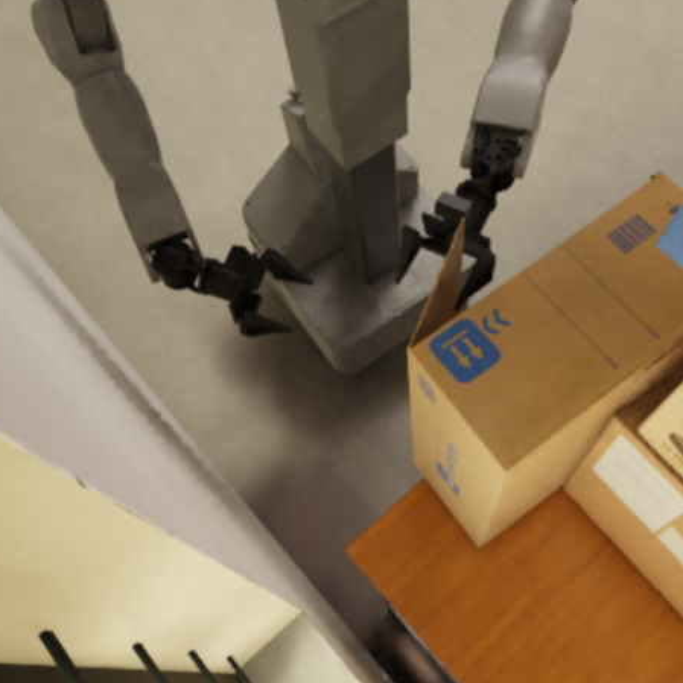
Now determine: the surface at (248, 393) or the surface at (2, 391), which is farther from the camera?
the surface at (248, 393)
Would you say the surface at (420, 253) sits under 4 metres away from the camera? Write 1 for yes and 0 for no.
1
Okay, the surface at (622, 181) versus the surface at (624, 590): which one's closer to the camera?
the surface at (624, 590)
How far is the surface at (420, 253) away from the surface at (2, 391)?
around 1.81 metres
